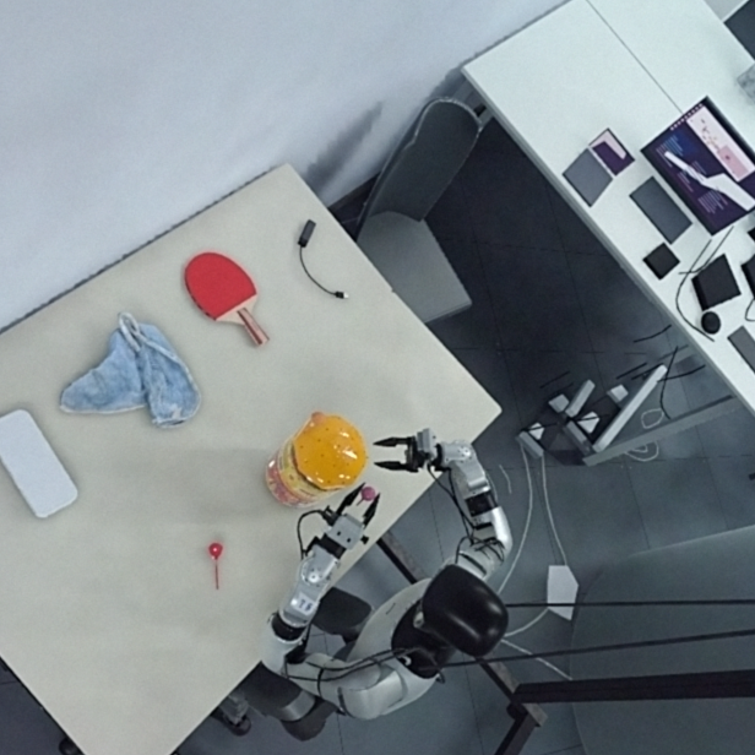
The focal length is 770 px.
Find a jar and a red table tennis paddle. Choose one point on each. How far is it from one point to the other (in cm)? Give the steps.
Jar: pixel (291, 489), depth ≈ 155.2 cm
Red table tennis paddle: pixel (221, 298), depth ≈ 172.7 cm
Offset in the image plane ≈ 44.1 cm
Depth offset = 172.7 − 155.2 = 17.5 cm
Distance = √(offset in the image plane² + depth offset²) = √(44.1² + 17.5²) = 47.4 cm
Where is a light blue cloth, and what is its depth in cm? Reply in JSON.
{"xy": [136, 385], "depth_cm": 157.1}
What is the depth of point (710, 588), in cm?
238.6
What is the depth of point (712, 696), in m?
1.87
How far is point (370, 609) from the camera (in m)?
1.74
